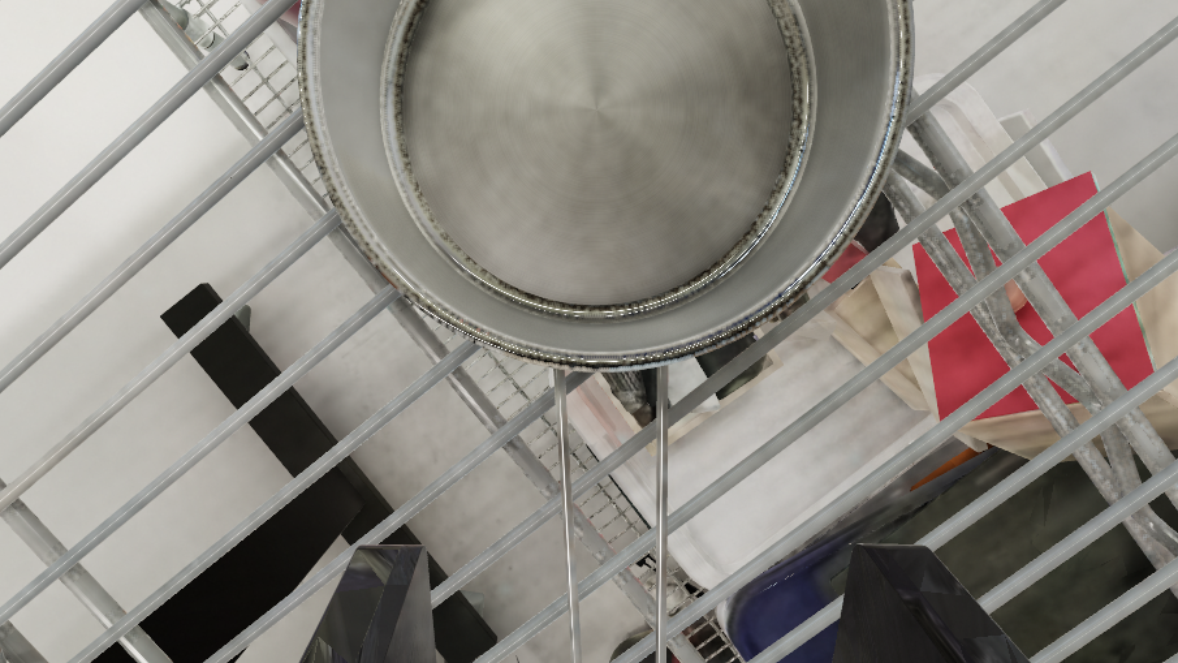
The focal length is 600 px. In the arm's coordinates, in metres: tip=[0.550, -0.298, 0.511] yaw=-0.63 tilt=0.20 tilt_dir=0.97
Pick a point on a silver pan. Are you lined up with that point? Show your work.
Silver pan: pixel (676, 17)
Where the gripper would land: (576, 316)
Error right in the picture ~ 0.013 m
Error up in the picture ~ 0.090 m
Picture right, in the arm's axes = (cos(yaw), sin(yaw)) = (cos(-0.63), sin(-0.63)) = (0.808, -0.589)
Picture up, in the arm's axes = (-sin(yaw), cos(yaw)) = (0.589, 0.808)
Move = error right * picture right + error up * picture up = 0.013 * (0.808, -0.589) + 0.090 * (0.589, 0.808) = (0.064, 0.065) m
Target = tip + move = (0.550, -0.298) + (0.064, 0.065) = (0.614, -0.233) m
Distance to move = sqrt(0.064**2 + 0.065**2) = 0.091 m
Lined up (within 0.02 m)? 0.091 >= 0.02, so no
